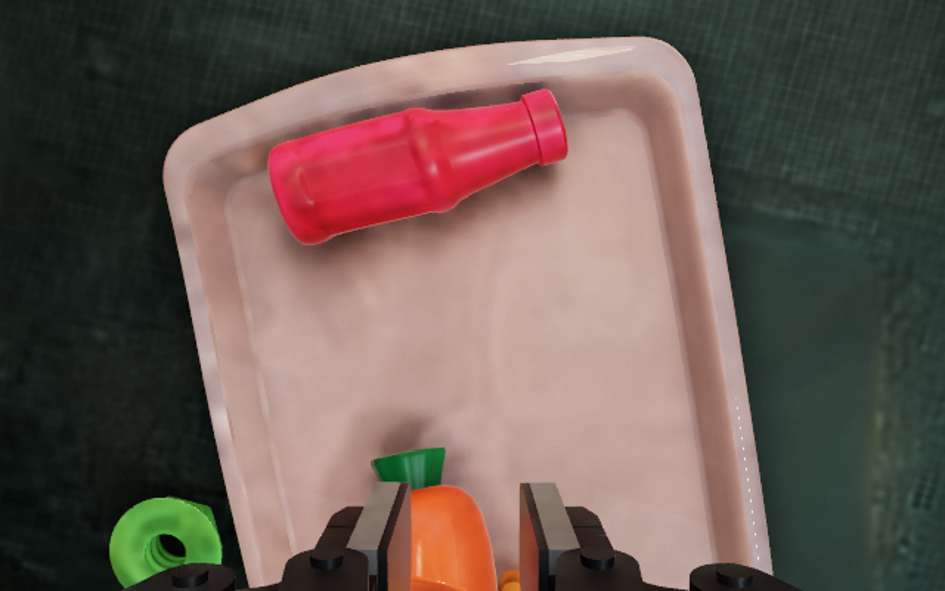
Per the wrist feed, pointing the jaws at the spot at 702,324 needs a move up.
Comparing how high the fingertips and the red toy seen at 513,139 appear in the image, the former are lower.
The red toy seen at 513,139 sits 0.11 m from the gripper's fingertips.
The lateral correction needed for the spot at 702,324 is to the right.
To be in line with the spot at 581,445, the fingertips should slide 0.03 m right.
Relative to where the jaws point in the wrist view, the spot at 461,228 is 0.06 m up.
